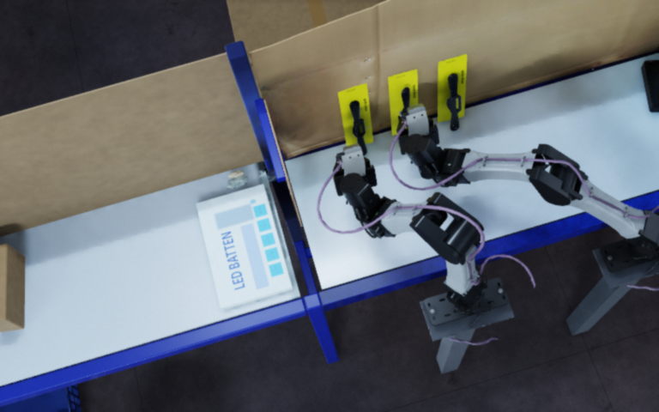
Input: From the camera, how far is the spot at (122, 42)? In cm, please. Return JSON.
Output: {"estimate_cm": 322}
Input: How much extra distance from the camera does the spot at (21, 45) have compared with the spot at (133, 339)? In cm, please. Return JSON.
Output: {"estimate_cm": 127}
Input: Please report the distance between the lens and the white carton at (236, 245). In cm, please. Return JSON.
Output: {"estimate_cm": 204}
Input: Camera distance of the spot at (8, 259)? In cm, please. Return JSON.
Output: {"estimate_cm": 198}
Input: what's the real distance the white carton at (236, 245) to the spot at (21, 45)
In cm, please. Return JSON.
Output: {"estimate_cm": 178}
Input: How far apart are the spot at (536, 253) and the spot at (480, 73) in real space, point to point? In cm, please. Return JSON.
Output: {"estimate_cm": 94}
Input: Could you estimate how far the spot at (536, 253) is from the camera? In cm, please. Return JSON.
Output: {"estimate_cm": 276}
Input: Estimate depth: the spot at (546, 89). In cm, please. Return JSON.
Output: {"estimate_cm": 217}
